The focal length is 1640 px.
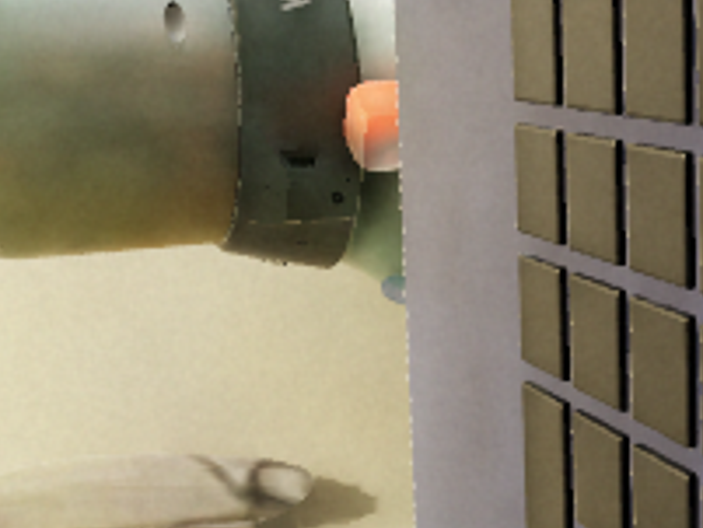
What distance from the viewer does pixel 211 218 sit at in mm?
540

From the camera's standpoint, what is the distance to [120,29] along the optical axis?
1.665 ft

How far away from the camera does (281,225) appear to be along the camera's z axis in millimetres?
534

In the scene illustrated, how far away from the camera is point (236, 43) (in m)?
0.52

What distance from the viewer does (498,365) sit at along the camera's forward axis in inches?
9.97

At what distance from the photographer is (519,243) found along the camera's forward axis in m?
0.24

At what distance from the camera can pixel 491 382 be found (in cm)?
25.7

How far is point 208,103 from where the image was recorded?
51.5 centimetres

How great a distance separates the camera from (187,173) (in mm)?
522
